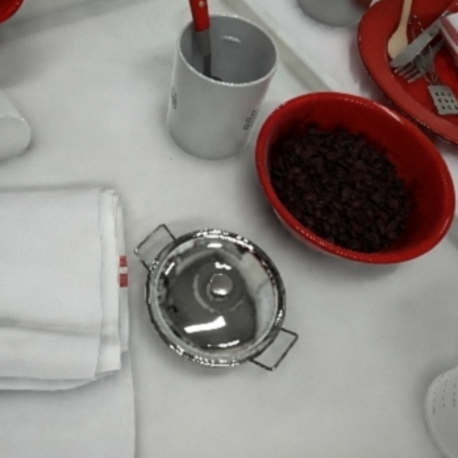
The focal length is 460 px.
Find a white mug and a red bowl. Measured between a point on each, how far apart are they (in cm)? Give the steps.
White mug: pixel (241, 50), depth ≈ 39.9 cm
Red bowl: pixel (313, 107), depth ≈ 40.3 cm
Difference across the image ≈ 8.0 cm
Depth difference = 40.3 - 39.9 = 0.4 cm
Distance = √(difference across the image² + depth difference²) = √(8.0² + 0.4²) = 8.0 cm
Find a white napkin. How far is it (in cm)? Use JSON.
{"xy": [34, 317], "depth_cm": 30.3}
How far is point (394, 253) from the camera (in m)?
0.331
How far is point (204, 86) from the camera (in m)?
0.341
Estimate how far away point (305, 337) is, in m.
0.344
